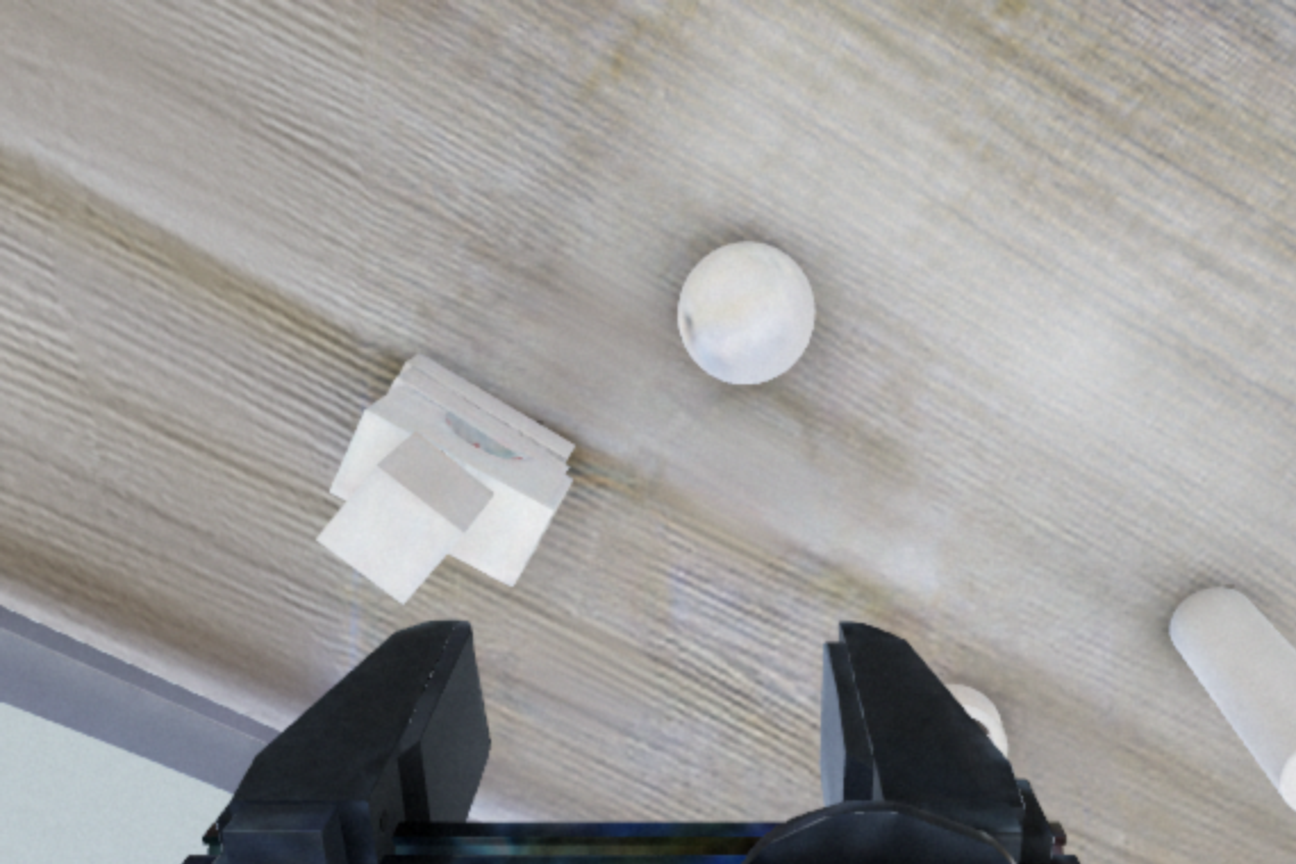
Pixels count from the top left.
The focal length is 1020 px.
Question: What would you say the width of the cube is?
A. 0.013 meters
B. 0.006 meters
C. 0.029 meters
Answer: C

Question: The wooden ball width?
A. 0.083 meters
B. 0.041 meters
Answer: B

Question: Roughly how far is the wooden ball @ x=751, y=339 from the cube @ x=387, y=517 in the actual scene?
A. 0.055 meters
B. 0.113 meters
C. 0.027 meters
Answer: B

Question: The cube — real length?
A. 0.020 meters
B. 0.041 meters
C. 0.029 meters
Answer: B

Question: Depth of the arch @ x=514, y=483 from the viewer?
A. 0.168 meters
B. 0.304 meters
Answer: B

